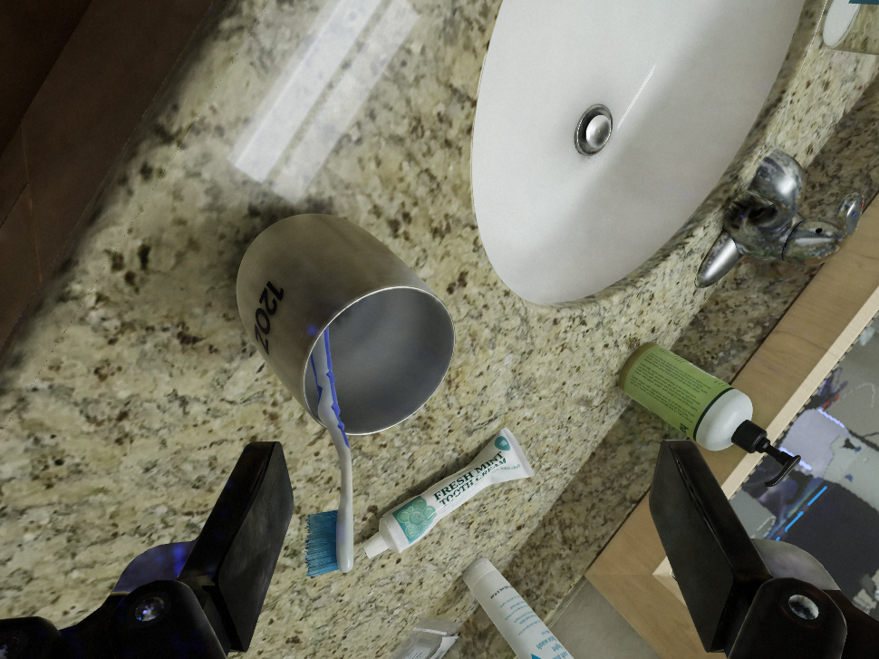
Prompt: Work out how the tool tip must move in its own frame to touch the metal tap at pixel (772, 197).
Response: right: 26.2cm, down: 3.0cm and forward: 35.8cm

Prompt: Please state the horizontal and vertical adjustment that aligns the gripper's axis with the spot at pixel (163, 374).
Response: left: 17.0cm and down: 7.6cm

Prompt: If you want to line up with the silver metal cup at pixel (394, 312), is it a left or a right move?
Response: left

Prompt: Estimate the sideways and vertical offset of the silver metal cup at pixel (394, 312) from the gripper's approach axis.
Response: left: 4.2cm and down: 4.9cm

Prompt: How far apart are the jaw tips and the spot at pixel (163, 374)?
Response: 23.7cm

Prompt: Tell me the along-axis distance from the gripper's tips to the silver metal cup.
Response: 17.3cm

